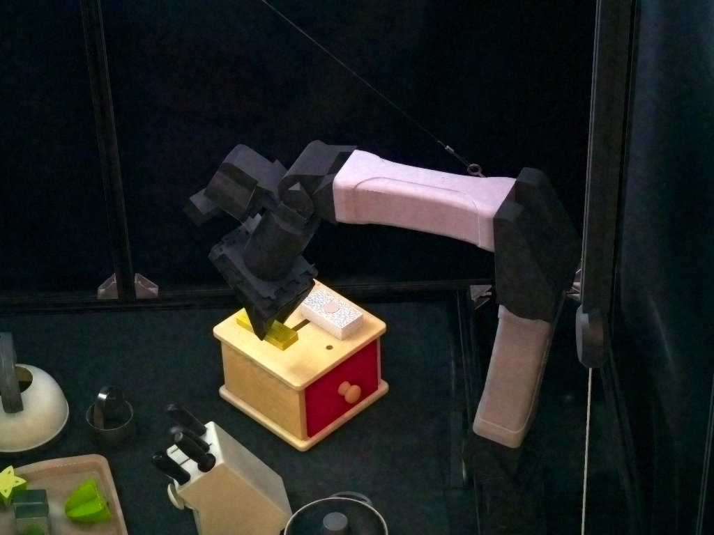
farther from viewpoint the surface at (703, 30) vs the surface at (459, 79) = surface at (459, 79)
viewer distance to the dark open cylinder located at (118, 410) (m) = 2.41
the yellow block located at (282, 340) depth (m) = 2.23
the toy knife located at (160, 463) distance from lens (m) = 2.15
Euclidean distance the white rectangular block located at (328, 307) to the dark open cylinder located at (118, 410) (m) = 0.29
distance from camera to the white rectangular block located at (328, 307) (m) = 2.37
